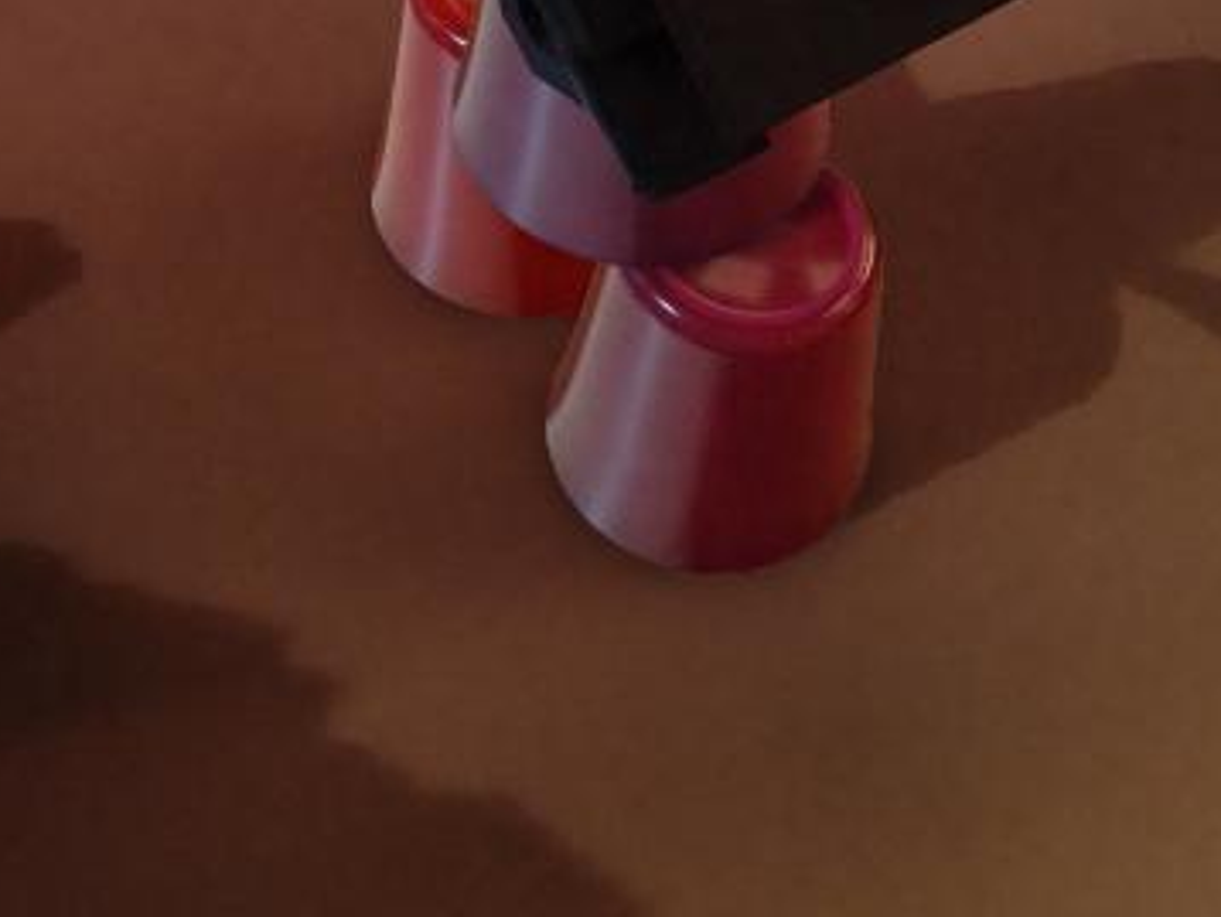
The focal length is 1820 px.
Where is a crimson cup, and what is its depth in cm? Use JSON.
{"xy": [728, 424], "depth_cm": 36.5}
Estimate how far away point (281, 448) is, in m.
0.412
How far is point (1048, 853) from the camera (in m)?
0.384
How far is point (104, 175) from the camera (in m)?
0.445
